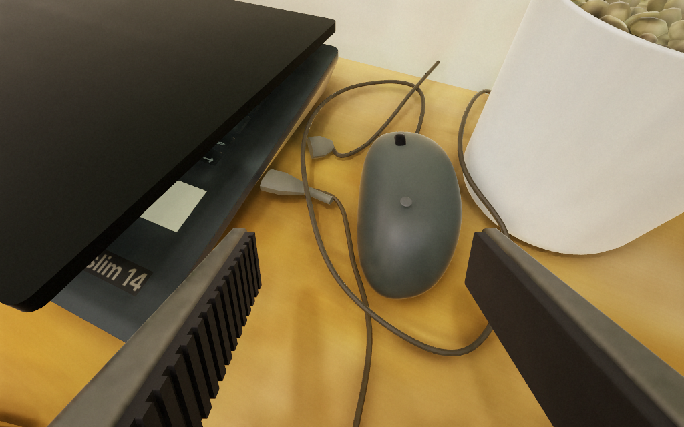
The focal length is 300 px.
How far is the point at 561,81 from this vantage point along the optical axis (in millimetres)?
106

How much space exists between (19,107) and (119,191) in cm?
8.7

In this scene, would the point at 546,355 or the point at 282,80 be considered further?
the point at 282,80

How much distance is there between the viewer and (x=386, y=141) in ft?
0.60

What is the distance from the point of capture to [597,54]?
0.09 metres

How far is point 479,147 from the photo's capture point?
6.42 inches

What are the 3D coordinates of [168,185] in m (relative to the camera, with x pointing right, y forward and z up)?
(-0.069, 0.118, 0.011)

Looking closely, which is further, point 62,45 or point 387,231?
point 62,45

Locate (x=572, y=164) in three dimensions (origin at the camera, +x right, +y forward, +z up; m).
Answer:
(0.092, 0.118, 0.020)

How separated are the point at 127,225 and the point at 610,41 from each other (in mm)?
168

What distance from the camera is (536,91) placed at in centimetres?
11.7

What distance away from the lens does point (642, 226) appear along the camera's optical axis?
0.13 metres

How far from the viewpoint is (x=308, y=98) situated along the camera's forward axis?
20.5 cm

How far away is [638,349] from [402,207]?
10.4 centimetres

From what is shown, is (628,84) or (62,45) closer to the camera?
(628,84)

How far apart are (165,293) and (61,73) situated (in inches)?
5.19

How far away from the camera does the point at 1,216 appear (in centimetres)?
10.1
